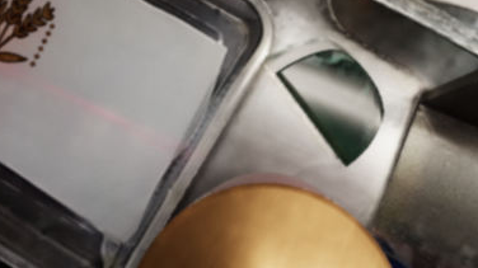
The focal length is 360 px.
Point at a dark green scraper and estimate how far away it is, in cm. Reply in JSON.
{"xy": [327, 81], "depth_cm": 28.3}
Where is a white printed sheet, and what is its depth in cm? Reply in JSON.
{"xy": [73, 70], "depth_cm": 28.4}
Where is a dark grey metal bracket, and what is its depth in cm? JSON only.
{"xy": [453, 188], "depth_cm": 27.0}
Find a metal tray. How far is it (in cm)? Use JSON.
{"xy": [448, 19], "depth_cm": 25.1}
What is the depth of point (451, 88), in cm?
23.1
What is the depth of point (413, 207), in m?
0.268
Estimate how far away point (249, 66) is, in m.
0.268
